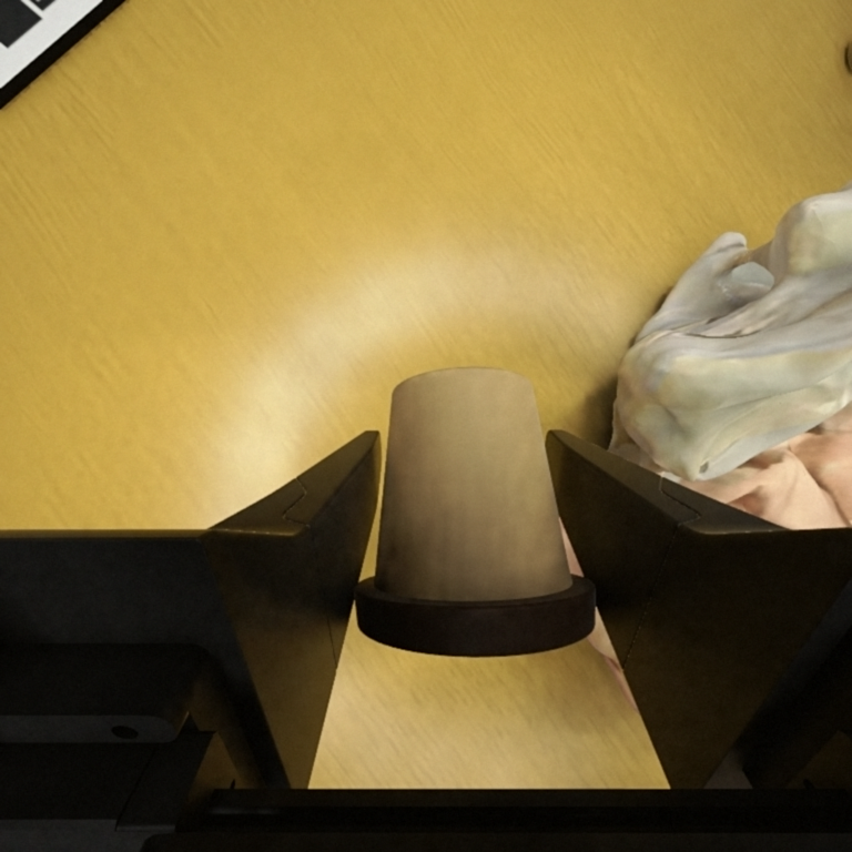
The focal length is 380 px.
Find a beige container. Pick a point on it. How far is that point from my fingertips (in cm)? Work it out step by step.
Where the fingertips would meet: at (459, 447), depth ≈ 11.1 cm
Beige container: at (489, 438), depth ≈ 7.8 cm
Ahead = object depth - fingertip depth = 7.8 - 11.1 = -3.3 cm
Right of the fingertips ≈ 0.3 cm
Down from the fingertips ≈ -0.4 cm
Straight-line distance = √(ahead² + right² + down²) = √((-3.3)² + 0.3² + (-0.4)²) = 3.3 cm
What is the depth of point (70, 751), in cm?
3.7
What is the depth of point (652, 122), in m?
0.227
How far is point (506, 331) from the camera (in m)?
0.206
